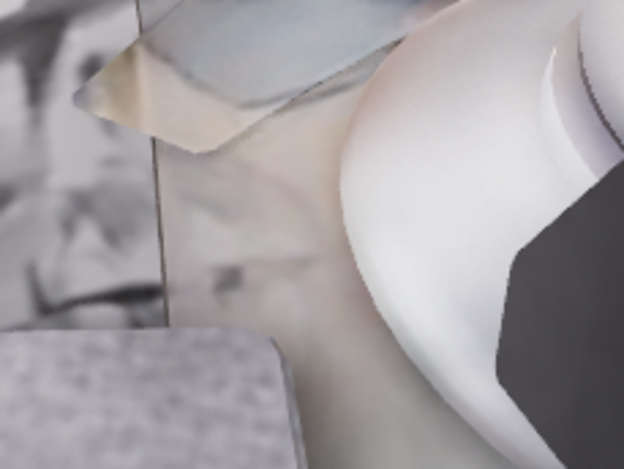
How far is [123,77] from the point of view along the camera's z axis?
0.566 feet

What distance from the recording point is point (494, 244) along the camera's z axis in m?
0.143

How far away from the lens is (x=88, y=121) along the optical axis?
6.46 inches

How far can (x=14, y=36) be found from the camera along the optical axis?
0.576 feet

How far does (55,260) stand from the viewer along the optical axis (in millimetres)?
144

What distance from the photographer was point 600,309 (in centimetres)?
7.3

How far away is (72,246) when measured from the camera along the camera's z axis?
146 mm

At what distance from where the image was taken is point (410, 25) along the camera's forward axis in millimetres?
193
